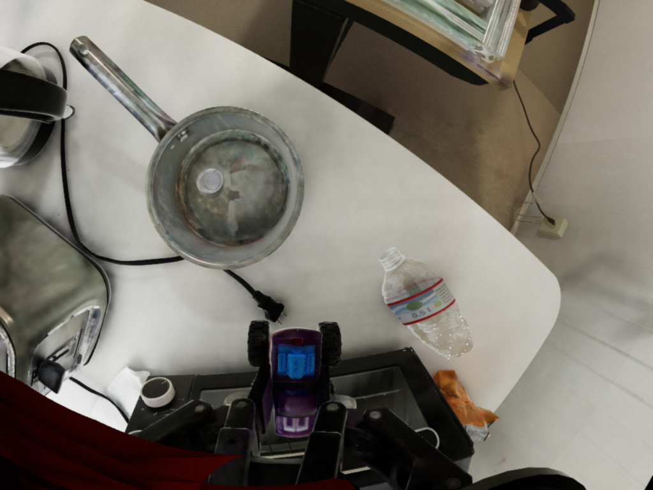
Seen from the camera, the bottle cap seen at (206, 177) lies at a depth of 0.356 m.
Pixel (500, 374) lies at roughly 0.481 m from the camera.
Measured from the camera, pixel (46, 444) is 0.010 m away.
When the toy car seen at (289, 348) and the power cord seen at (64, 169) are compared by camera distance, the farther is the power cord.
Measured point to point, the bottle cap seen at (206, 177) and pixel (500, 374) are 0.546 m apart.
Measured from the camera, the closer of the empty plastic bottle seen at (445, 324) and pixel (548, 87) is the empty plastic bottle seen at (445, 324).
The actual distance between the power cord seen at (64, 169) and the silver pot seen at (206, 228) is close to 0.219 m.
